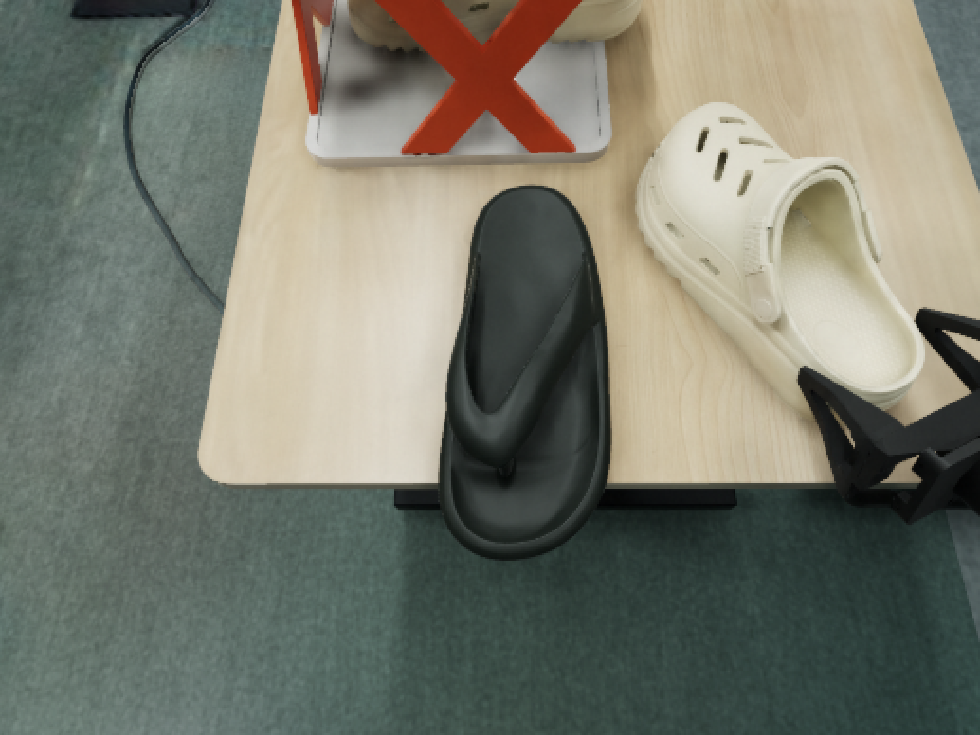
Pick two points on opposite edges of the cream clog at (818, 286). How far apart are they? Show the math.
True size: about 24.2 cm
Opposite edges: (675, 125), (909, 388)
Size in pixels = sqrt((909 - 675)^2 + (388 - 125)^2) = 352 px
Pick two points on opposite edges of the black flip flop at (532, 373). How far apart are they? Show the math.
True size: about 11.3 cm
Opposite edges: (449, 366), (610, 380)
Size in pixels = sqrt((610 - 449)^2 + (380 - 366)^2) = 162 px
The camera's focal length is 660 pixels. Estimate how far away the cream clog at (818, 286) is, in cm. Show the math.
Depth = focal length * true size / size in pixels = 660 * 24.2 / 352 = 45.4 cm
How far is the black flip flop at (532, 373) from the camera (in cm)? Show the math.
Depth = focal length * true size / size in pixels = 660 * 11.3 / 162 = 46.0 cm
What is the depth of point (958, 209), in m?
0.520
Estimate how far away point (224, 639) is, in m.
1.010
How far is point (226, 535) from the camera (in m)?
1.072
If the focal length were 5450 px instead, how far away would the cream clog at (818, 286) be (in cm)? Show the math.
Depth = focal length * true size / size in pixels = 5450 * 24.2 / 352 = 374.7 cm
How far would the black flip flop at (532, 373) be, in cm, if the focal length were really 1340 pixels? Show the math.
Depth = focal length * true size / size in pixels = 1340 * 11.3 / 162 = 93.5 cm
